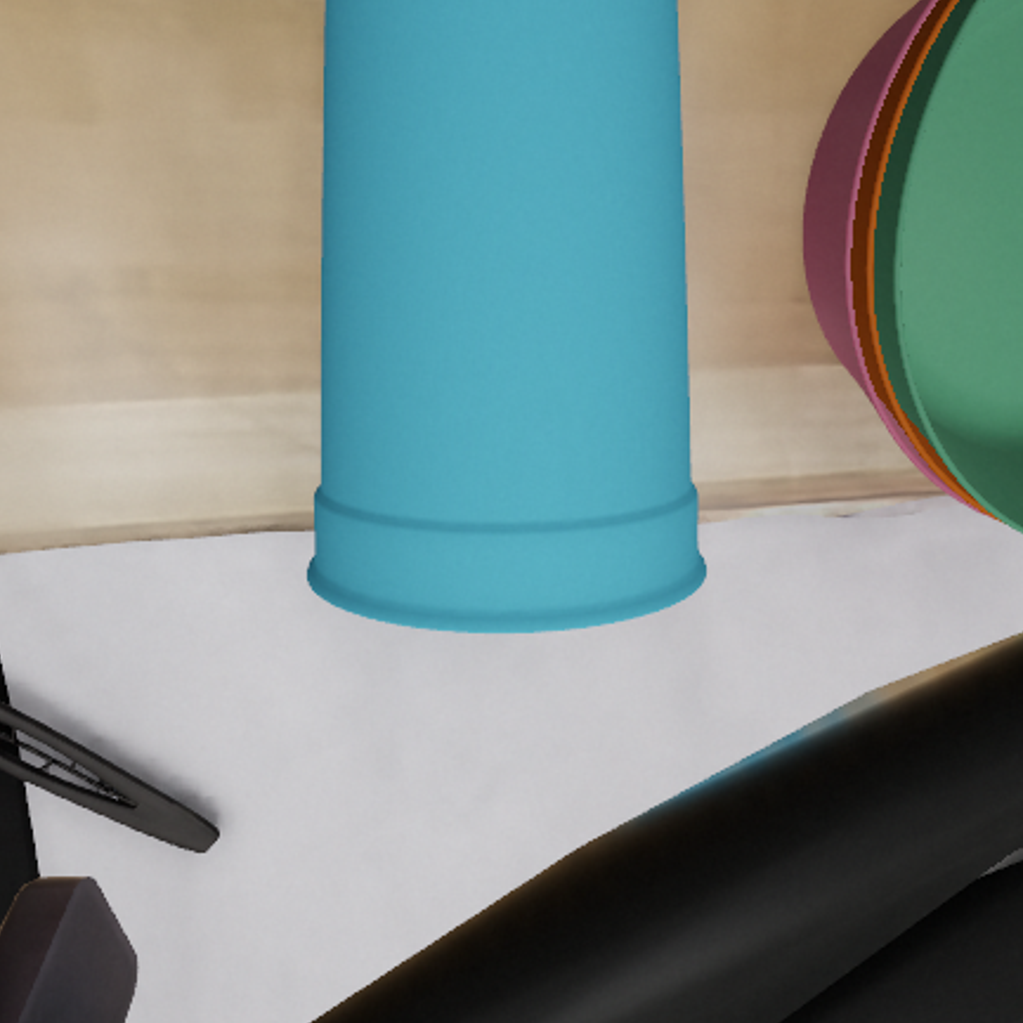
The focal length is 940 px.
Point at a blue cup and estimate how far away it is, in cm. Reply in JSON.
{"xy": [563, 365], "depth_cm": 14.1}
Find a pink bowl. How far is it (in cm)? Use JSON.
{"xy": [858, 126], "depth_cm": 16.3}
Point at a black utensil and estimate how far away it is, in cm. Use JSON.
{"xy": [140, 799], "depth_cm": 22.0}
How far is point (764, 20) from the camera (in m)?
0.190
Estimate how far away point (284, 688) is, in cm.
22.2
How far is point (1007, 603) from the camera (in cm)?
24.8
